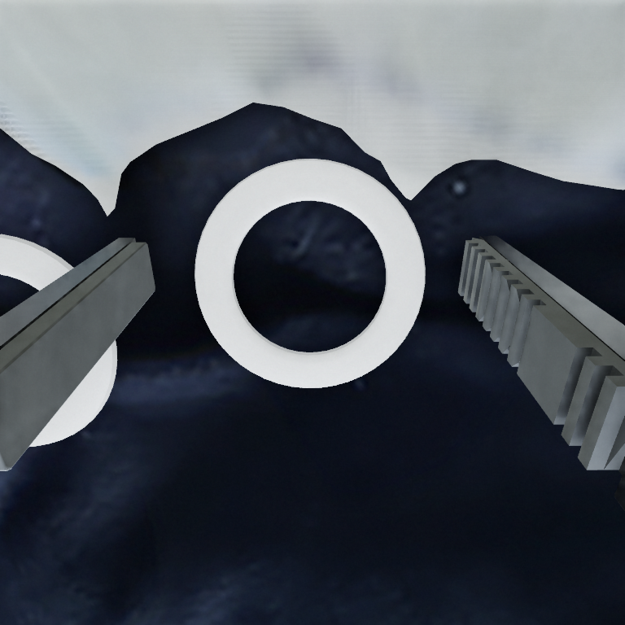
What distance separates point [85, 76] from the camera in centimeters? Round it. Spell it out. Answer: eight centimetres
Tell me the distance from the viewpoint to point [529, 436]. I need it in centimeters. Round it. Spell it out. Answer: twelve centimetres
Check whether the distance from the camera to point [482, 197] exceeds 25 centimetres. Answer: no
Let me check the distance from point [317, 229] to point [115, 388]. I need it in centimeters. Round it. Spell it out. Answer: seven centimetres
